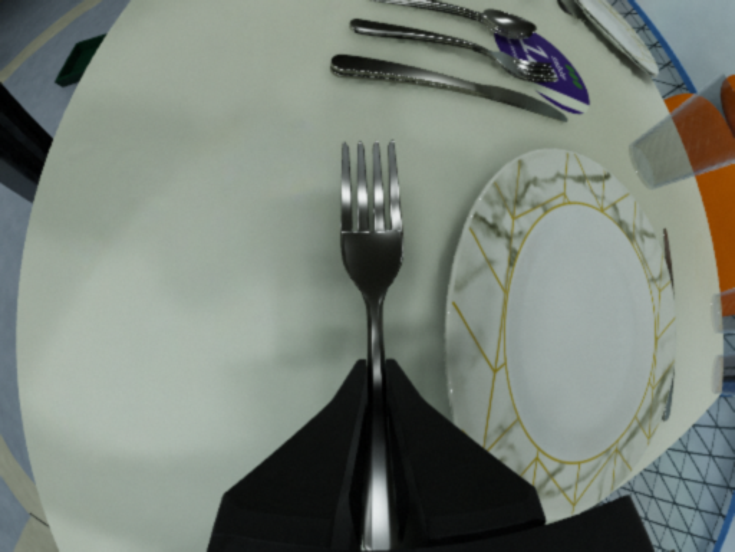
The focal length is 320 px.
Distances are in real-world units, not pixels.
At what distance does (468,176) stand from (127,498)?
271 millimetres

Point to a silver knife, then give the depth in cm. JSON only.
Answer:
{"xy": [373, 66], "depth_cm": 17.3}

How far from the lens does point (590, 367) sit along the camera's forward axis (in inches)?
6.87

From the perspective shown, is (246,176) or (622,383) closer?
(246,176)

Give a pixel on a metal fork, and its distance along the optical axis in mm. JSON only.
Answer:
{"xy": [516, 69], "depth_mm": 212}

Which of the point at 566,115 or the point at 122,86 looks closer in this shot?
the point at 122,86

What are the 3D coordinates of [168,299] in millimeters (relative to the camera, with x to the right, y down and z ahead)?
(-95, 11, 132)

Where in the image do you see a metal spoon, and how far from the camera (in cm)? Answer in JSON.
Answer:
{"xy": [506, 23], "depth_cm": 22.2}

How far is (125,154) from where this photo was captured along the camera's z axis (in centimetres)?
13.6

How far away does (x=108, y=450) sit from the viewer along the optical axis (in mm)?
108

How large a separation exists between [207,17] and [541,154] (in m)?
0.260

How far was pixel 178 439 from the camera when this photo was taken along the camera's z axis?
0.395 feet

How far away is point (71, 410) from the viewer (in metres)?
0.106

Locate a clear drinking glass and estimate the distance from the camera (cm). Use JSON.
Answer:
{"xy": [686, 144], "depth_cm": 16.9}

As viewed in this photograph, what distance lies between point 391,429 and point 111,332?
5.48 inches

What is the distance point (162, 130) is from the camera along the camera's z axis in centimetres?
14.4

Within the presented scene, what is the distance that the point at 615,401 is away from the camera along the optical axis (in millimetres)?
176

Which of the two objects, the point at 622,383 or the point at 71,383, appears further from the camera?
the point at 622,383

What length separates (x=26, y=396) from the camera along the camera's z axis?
0.097 metres

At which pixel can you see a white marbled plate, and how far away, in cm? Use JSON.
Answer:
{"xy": [628, 39], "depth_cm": 34.6}

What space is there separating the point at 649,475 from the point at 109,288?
63.95 inches

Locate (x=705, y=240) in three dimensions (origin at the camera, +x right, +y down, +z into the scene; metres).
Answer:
(0.517, -0.054, 0.287)
